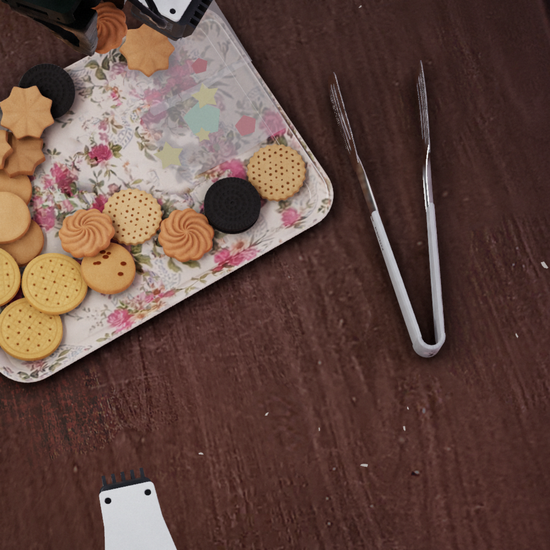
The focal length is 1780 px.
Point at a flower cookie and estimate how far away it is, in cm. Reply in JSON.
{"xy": [19, 109], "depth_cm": 140.7}
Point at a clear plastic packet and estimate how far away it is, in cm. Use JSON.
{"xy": [175, 132], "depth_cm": 143.5}
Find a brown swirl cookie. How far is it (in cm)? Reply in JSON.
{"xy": [92, 225], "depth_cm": 138.6}
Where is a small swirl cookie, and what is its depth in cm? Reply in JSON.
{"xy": [192, 231], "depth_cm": 139.8}
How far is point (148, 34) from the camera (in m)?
1.443
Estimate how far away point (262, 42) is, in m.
1.470
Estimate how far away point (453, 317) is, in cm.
140.4
